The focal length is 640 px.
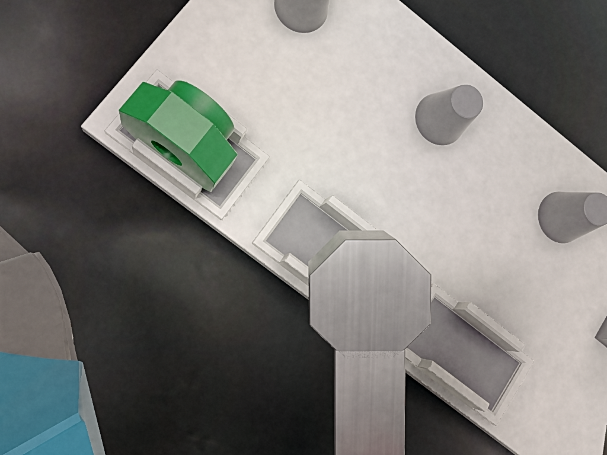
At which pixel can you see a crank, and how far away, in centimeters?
(353,297), 12.5 centimeters

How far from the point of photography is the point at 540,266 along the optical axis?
11.24 inches

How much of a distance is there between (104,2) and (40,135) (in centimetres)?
6.2

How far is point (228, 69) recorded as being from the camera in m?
0.264

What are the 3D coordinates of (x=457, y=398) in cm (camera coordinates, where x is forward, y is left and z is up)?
(26.9, -6.5, -7.2)

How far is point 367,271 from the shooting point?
0.125 meters

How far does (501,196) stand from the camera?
0.285 meters

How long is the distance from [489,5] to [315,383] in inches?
7.71

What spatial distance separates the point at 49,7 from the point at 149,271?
0.377 feet

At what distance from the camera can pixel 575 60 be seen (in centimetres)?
31.3

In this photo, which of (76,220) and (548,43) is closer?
(76,220)

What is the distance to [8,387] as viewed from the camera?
76 mm

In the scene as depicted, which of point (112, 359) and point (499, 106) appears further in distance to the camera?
point (499, 106)

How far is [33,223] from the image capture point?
0.814 ft

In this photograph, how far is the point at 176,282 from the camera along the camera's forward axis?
0.258m

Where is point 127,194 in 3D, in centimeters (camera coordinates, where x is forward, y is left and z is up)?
(25.7, 7.1, 1.3)

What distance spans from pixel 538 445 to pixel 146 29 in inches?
9.60

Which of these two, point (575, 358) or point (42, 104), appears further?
point (575, 358)
